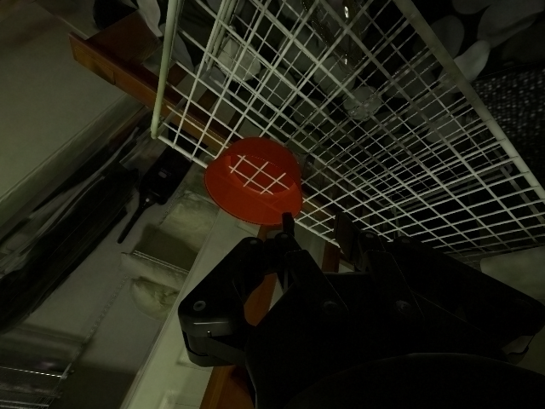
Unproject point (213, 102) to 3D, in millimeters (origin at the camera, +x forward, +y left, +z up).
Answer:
(602, 174, 300)

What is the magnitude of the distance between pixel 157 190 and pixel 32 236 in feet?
2.418

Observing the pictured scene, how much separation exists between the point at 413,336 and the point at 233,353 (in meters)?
0.060

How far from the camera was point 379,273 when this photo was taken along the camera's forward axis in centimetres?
8.6

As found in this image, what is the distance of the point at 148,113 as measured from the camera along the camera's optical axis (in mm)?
1662

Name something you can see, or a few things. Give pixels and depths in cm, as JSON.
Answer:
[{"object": "red bowl", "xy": [235, 200], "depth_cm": 29.1}, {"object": "black handheld gadget", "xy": [159, 185], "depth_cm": 169.4}, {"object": "white wire shelf rack", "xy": [216, 48], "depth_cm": 32.2}]

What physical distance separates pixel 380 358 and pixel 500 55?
591 mm

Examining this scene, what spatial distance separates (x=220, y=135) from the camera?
1.791 ft

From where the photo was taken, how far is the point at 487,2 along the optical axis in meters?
0.331

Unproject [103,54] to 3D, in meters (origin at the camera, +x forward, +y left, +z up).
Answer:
(0.441, 0.365, 0.323)

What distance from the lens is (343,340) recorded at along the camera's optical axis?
0.065m

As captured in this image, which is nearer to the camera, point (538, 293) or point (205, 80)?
point (538, 293)

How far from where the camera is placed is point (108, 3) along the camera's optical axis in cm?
113.9

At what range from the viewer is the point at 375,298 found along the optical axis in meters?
0.081

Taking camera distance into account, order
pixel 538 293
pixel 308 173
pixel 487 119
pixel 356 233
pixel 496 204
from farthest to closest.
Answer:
pixel 308 173 → pixel 496 204 → pixel 538 293 → pixel 487 119 → pixel 356 233

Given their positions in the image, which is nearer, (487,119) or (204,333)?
(204,333)

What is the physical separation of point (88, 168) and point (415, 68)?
166.6cm

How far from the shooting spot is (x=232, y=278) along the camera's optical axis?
9.1 centimetres
